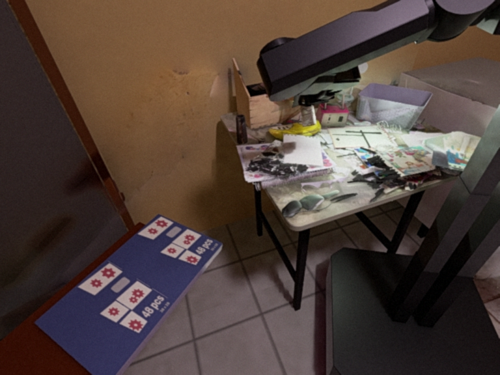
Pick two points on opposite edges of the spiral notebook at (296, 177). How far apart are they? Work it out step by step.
Physical span: about 24.0 cm
Opposite edges: (261, 185), (331, 170)
Span in pixels = sqrt((331 - 261)^2 + (185 - 170)^2) = 72 px
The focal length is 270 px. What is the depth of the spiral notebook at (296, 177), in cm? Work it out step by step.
Distance from the camera = focal length * physical span / span in pixels = 270 * 24.0 / 72 = 90.0 cm
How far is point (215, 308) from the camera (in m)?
1.419
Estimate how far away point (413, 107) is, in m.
1.049
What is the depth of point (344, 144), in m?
1.048
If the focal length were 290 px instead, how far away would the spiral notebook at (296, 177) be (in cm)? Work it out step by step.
Distance from the camera = focal length * physical span / span in pixels = 290 * 24.0 / 72 = 96.7 cm
